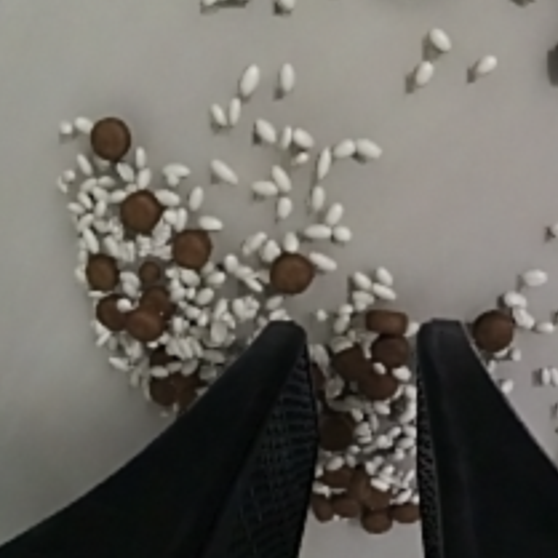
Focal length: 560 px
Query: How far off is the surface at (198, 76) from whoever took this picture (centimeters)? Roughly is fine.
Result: Roughly 9 centimeters.
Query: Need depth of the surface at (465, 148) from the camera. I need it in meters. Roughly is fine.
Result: 0.08 meters from the camera.
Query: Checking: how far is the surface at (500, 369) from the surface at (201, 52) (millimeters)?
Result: I get 80 millimeters.
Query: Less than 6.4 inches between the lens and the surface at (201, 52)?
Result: yep
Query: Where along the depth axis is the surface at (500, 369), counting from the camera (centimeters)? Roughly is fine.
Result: 10 centimeters or so.
